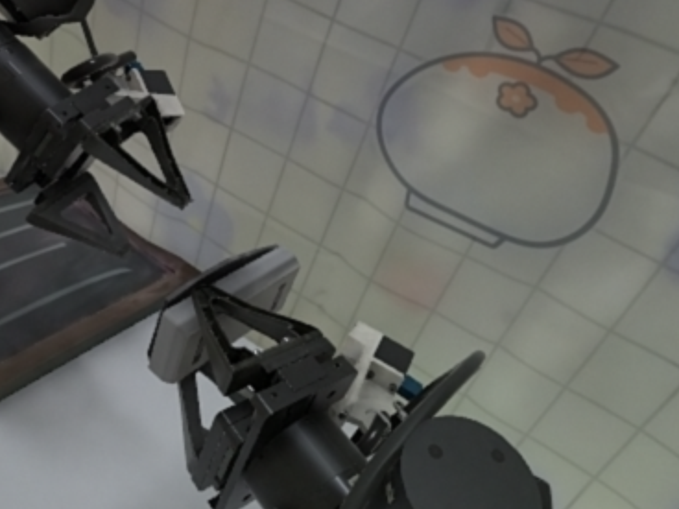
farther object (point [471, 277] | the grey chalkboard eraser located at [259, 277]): Point [471, 277].
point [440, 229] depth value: 524 mm.
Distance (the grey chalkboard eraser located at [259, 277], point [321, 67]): 249 mm.
